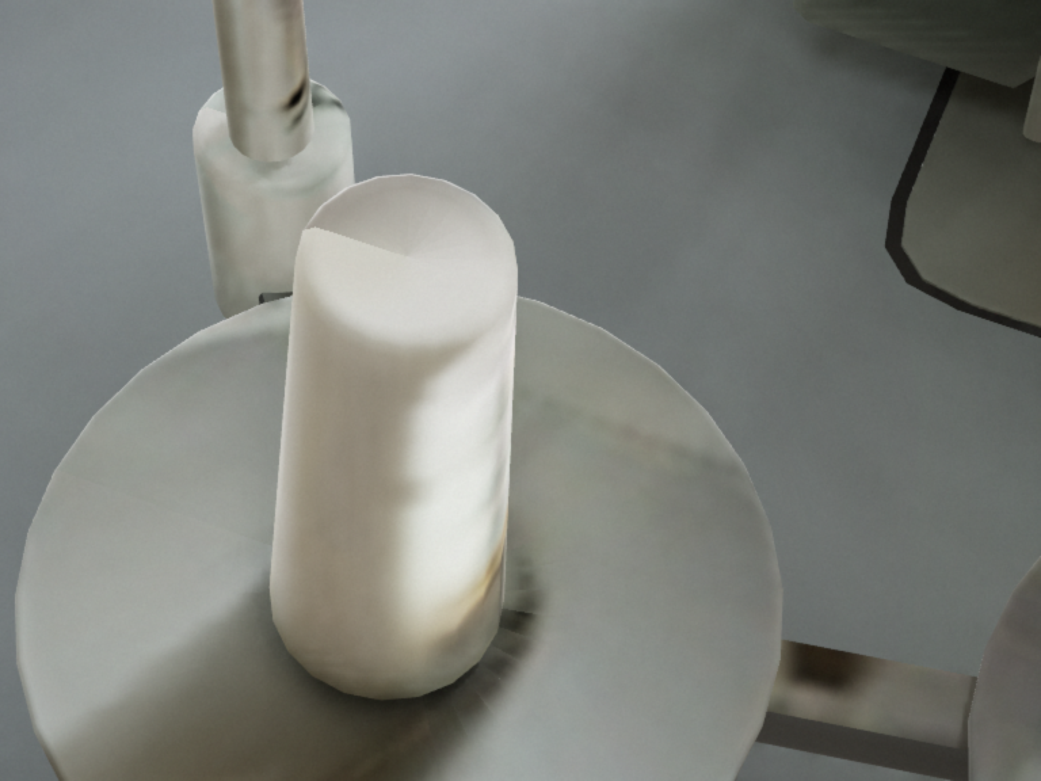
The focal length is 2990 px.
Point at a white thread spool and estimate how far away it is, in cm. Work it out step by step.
Position in the image: (399, 378)
Endpoints: (282, 429), (510, 444)
Span in the image = √((510 - 282)² + (444 - 429)²) = 228 px
Physical span ≈ 3.2 cm
Depth = focal length · physical span / span in the image = 2990 · 3.2 / 228 = 42.0 cm
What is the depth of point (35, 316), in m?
0.630
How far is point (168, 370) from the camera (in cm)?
49.0
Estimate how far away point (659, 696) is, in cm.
45.7
